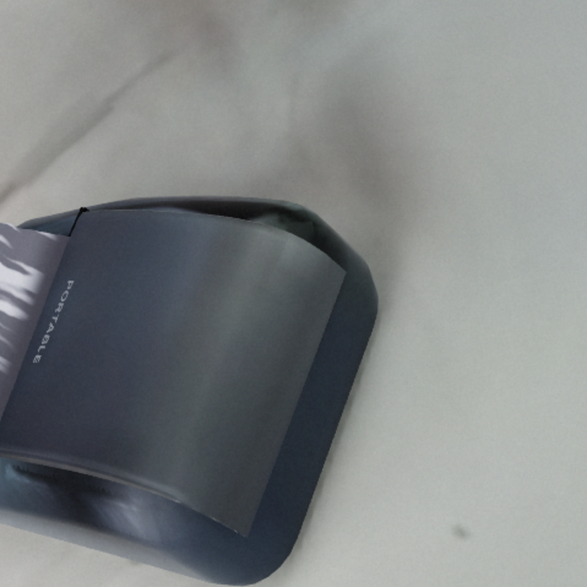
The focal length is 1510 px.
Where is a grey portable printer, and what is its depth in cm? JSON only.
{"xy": [104, 341], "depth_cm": 37.4}
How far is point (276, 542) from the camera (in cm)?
36.6
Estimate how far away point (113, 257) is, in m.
0.39
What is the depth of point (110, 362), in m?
0.37
